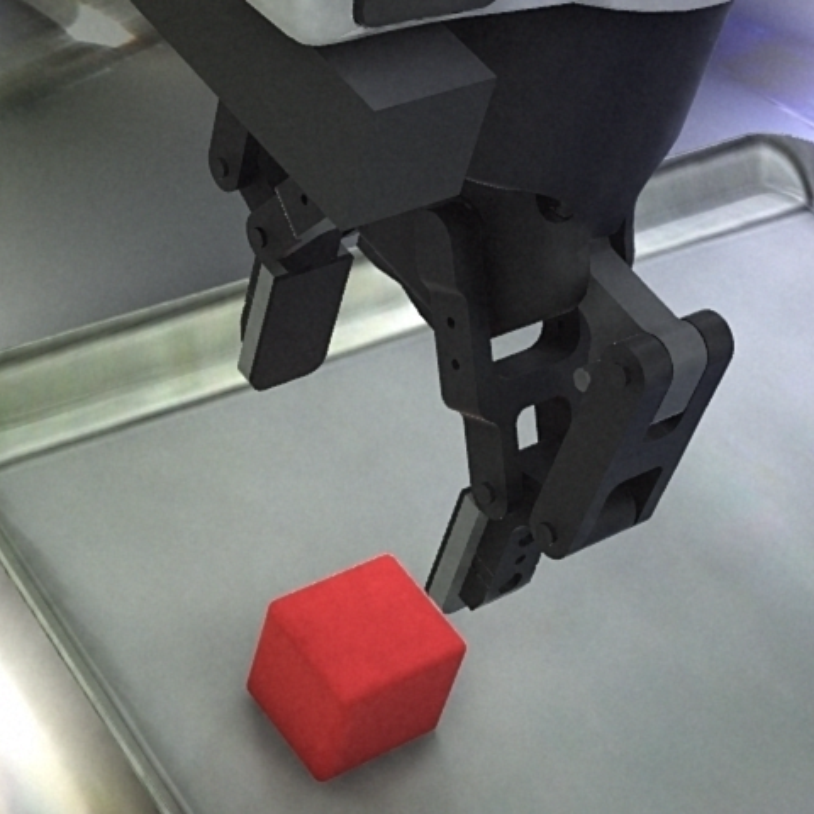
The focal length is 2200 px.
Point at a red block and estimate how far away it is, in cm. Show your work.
Position in the image: (372, 662)
Edges: (263, 709), (445, 618)
Apparent size = sqrt((445 - 263)**2 + (709 - 618)**2) = 203 px
True size ~ 5.4 cm
Distance = focal length * true size / apparent size = 2200 * 5.4 / 203 = 58.5 cm
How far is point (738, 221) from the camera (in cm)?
77.3
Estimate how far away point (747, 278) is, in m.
0.751
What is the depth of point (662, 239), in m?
0.755
